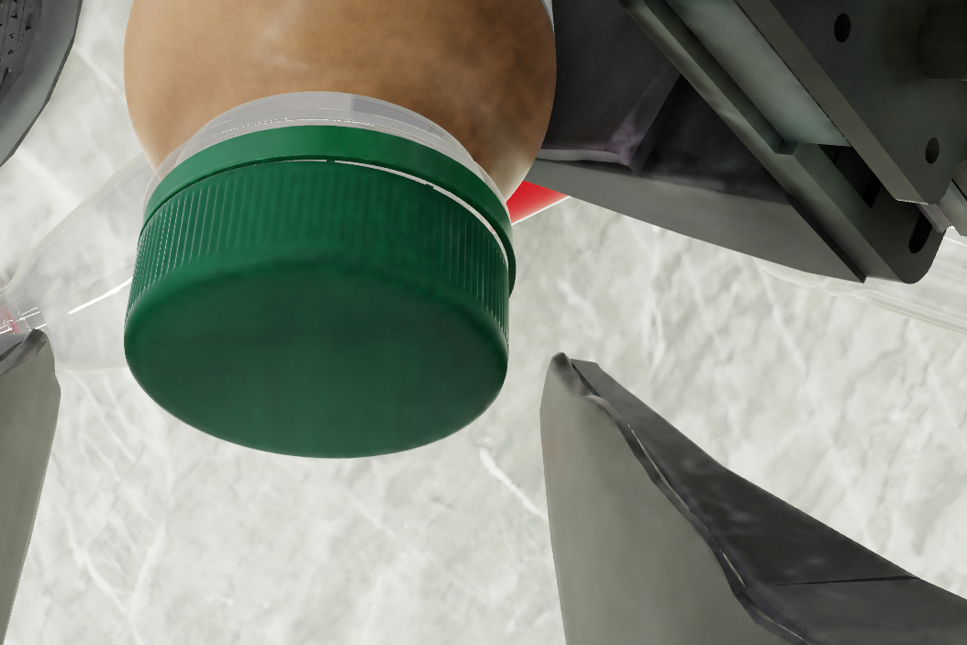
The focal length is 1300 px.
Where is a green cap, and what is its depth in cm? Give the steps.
Position in the image: (309, 302)
Endpoints: (126, 309), (508, 309)
Size in pixels = 508 − 126 = 382 px
Actual size ≈ 3.7 cm
Depth = focal length × actual size / size in pixels = 1300 × 3.7 / 382 = 12.6 cm
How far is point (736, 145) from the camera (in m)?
0.144
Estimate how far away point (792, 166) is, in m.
0.130
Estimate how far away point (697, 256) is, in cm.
37.9
